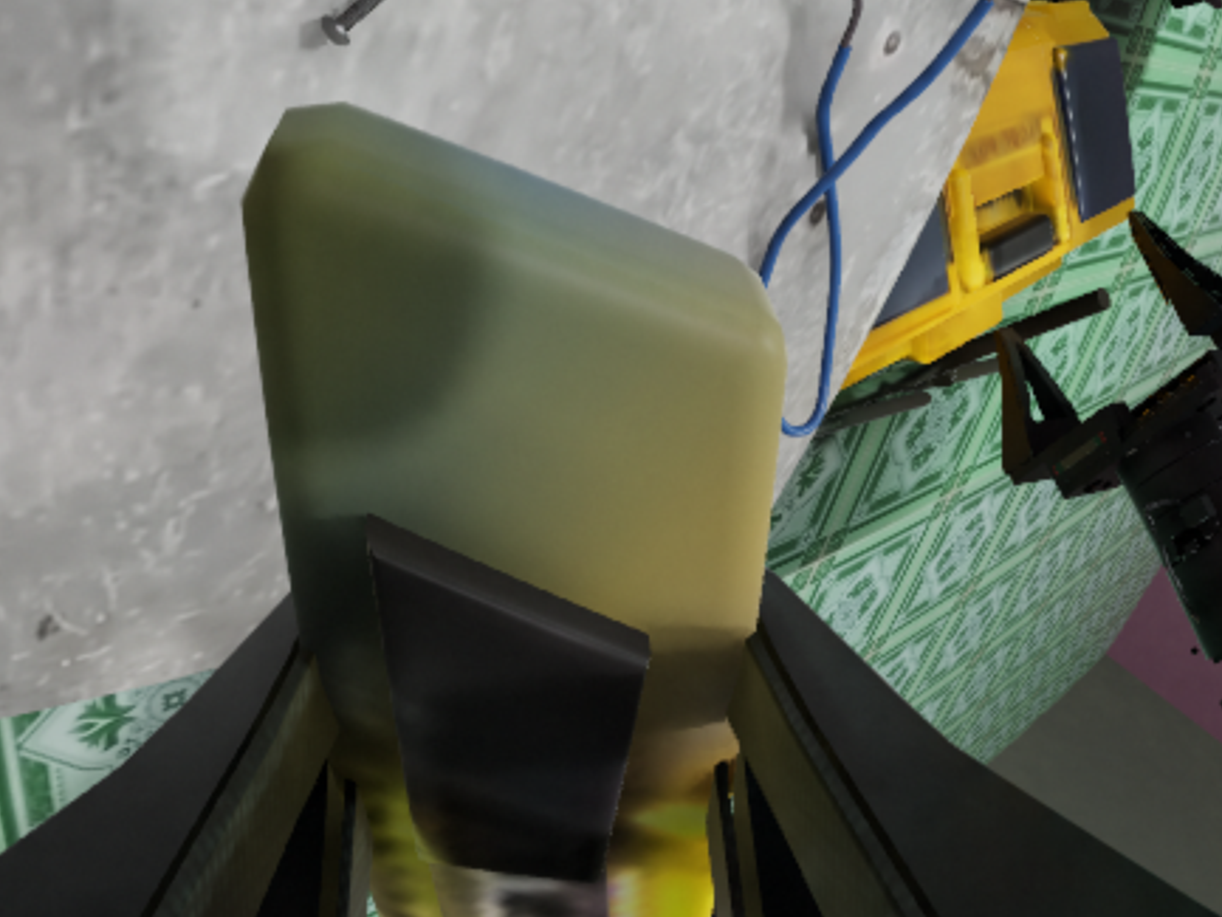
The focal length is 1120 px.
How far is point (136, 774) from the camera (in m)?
0.063
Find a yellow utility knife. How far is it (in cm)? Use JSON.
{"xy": [551, 794], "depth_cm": 8.6}
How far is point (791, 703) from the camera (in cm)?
7.1
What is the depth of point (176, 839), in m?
0.056
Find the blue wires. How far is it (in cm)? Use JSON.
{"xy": [944, 60], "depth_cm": 27.4}
